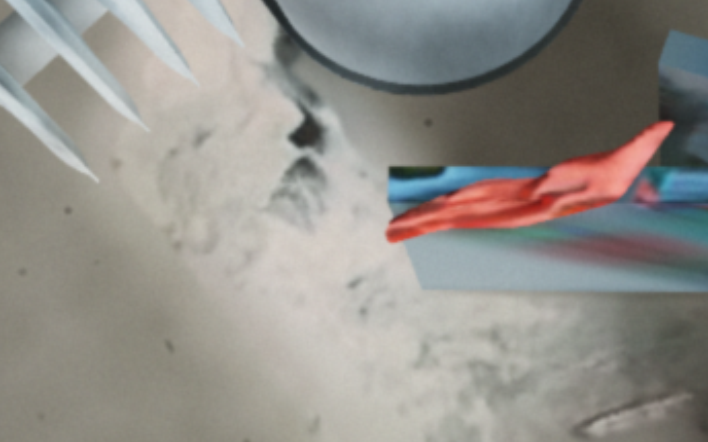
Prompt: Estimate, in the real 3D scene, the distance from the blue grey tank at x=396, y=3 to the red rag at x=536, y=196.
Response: approx. 0.21 m

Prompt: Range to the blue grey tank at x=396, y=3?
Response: approx. 1.29 m

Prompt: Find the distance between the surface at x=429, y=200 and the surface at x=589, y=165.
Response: approx. 0.12 m

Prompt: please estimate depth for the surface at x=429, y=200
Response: approx. 1.22 m

